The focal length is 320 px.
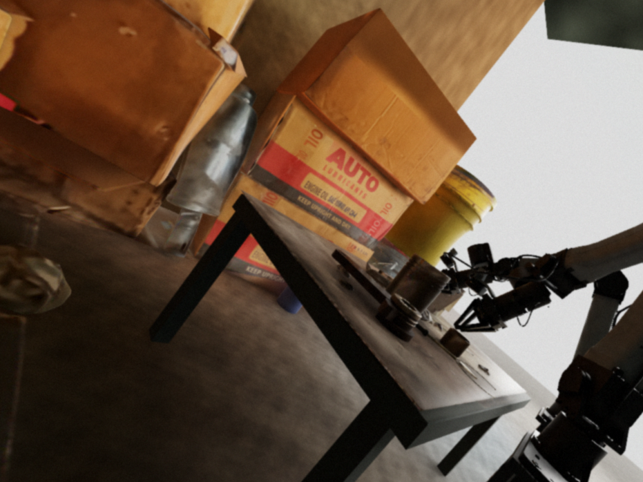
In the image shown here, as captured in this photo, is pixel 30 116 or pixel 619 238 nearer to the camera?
pixel 619 238

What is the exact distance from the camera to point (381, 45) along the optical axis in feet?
3.324

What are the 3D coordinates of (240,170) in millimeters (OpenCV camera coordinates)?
(-300, -273, 1293)

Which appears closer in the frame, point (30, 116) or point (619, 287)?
point (619, 287)

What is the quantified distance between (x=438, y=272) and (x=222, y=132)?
2.866 feet

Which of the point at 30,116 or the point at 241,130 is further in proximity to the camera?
the point at 241,130

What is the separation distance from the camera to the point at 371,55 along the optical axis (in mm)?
1025

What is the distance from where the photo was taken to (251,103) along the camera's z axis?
123.9cm

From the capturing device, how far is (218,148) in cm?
116.6

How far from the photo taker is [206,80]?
2.821ft

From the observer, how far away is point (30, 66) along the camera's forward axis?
76.7 cm

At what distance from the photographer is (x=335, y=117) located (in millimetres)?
1118

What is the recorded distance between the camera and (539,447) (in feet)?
1.200

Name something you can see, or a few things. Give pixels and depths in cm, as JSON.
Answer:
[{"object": "plain brown carton", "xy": [344, 77], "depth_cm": 105.3}, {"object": "printed carton", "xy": [296, 168], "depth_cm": 128.1}, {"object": "large brown carton", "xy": [89, 12], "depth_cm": 75.1}]

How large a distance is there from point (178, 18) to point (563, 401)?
40.72 inches

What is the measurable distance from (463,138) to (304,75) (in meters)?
0.661

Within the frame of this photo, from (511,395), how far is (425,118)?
0.964 metres

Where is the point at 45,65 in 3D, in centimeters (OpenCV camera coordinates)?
(-57.0, -36.7, 77.3)
